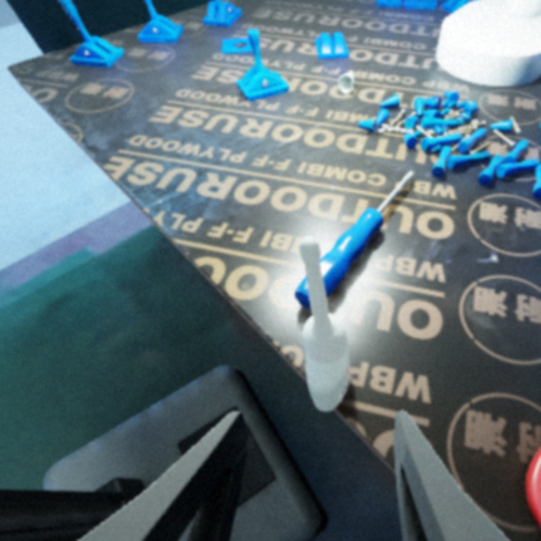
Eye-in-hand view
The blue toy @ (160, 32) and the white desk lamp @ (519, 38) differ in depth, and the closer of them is the white desk lamp.
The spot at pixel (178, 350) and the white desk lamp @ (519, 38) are 1124 mm apart.
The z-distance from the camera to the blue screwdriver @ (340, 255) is 192 mm.
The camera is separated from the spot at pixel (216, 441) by 78 mm.
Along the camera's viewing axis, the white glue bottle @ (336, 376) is 124 mm out.
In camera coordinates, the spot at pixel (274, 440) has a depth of 716 mm.
